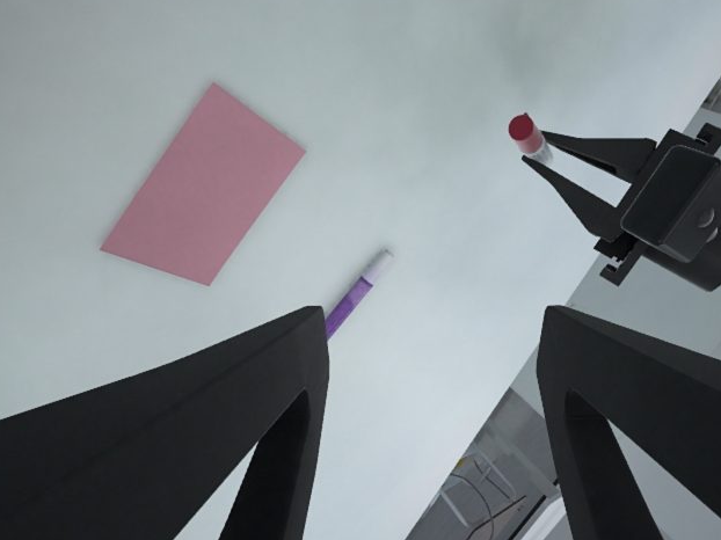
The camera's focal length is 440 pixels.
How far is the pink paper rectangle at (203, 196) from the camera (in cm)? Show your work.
True size ≈ 12.3 cm
Edge pixels: (154, 268), (259, 116)
Size in pixels = √((259 - 154)² + (268 - 116)²) = 185 px
Depth = focal length · true size / size in pixels = 440 · 12.3 / 185 = 29.3 cm
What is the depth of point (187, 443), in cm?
3.3
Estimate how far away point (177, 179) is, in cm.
27.2
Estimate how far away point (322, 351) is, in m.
0.073
